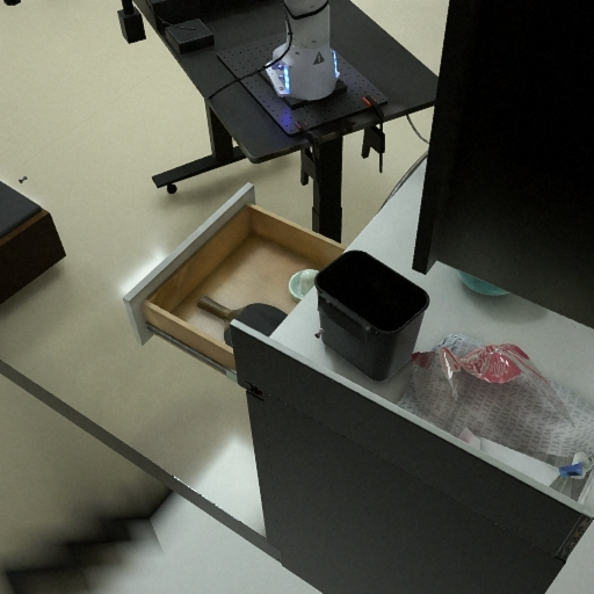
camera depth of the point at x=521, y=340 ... 4.5 ft
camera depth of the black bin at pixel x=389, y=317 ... 4.5 ft
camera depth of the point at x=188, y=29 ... 6.9 ft
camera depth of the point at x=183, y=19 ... 7.3 ft
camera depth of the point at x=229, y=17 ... 7.4 ft
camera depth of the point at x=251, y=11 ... 7.5 ft
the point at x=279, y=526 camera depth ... 5.8 ft
